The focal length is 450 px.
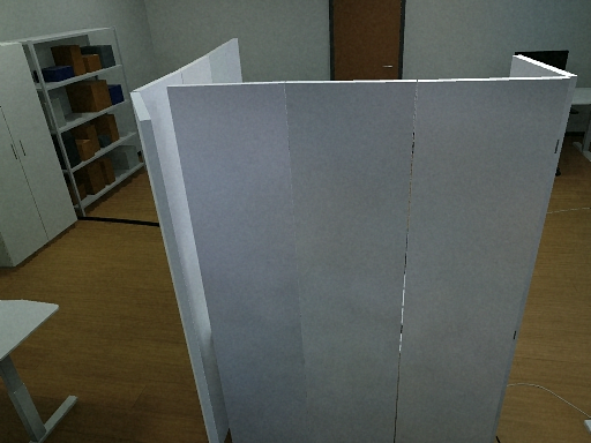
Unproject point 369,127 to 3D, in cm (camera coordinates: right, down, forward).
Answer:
(23.2, -29.3, 140.5)

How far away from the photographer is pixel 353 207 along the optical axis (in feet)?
5.087

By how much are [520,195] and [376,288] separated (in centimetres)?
58.9

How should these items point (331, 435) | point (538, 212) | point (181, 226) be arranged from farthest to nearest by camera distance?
1. point (331, 435)
2. point (181, 226)
3. point (538, 212)

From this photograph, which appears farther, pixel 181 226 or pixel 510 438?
pixel 510 438

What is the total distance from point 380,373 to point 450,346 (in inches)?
12.63

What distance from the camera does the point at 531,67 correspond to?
146.7 centimetres

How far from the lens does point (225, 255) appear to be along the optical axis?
1761 mm

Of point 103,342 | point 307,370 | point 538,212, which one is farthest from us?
point 103,342

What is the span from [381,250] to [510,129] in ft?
1.873

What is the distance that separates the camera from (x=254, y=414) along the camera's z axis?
2.182 metres

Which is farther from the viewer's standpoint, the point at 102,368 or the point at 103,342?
the point at 103,342

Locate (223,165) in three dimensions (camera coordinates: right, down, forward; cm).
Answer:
(-25.3, -19.6, 157.8)

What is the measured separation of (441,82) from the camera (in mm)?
1292

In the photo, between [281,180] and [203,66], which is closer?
[281,180]

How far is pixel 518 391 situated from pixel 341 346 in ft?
4.333

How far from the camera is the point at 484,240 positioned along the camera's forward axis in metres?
1.503

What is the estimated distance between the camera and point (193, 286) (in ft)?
6.226

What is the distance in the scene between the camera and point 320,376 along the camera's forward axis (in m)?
1.989

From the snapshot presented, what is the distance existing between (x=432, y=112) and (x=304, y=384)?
1.326 metres

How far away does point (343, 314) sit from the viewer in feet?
5.864

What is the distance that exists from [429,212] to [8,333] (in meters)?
2.009

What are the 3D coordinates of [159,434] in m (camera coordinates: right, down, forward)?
(-0.728, 1.143, 2.419)
